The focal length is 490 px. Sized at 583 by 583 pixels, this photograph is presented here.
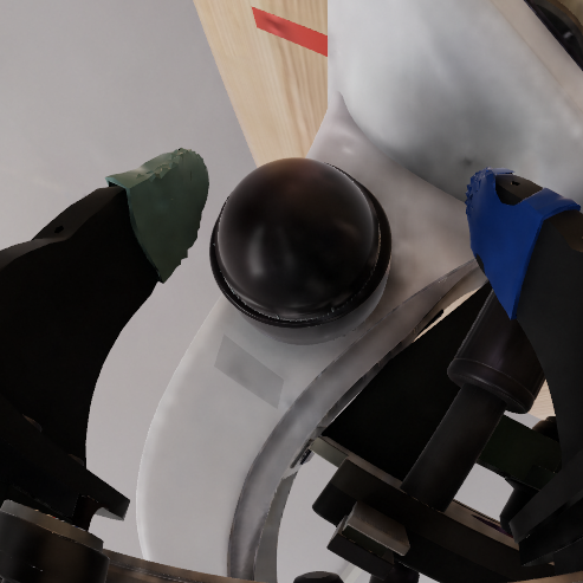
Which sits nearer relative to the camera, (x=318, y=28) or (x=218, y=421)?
(x=218, y=421)

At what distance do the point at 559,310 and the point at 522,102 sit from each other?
0.09m

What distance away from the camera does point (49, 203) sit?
83.3 centimetres

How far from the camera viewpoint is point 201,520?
0.16m

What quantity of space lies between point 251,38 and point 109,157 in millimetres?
665

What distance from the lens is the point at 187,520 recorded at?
159 mm

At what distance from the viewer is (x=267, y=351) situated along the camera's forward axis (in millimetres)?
172

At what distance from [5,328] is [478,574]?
0.12m

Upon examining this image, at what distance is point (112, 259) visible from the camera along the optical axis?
101 millimetres

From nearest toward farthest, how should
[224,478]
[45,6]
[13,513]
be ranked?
1. [13,513]
2. [224,478]
3. [45,6]

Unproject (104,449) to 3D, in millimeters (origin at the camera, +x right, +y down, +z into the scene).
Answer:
(-407, 357, 981)

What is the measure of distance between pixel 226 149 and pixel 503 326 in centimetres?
93.6

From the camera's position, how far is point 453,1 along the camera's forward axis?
0.12 m

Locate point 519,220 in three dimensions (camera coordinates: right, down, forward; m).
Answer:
(0.043, -0.012, 0.085)

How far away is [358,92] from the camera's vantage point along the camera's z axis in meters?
0.18

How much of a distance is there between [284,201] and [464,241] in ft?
0.29

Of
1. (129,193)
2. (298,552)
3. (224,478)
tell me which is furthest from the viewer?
(298,552)

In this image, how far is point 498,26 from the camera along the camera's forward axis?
0.12 m

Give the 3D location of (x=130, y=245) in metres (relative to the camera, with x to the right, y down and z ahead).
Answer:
(-0.036, -0.009, 0.105)

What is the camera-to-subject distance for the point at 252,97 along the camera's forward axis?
1.226ft

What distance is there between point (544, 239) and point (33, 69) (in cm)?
94.3

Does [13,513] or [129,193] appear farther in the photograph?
[129,193]

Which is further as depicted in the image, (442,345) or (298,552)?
(298,552)
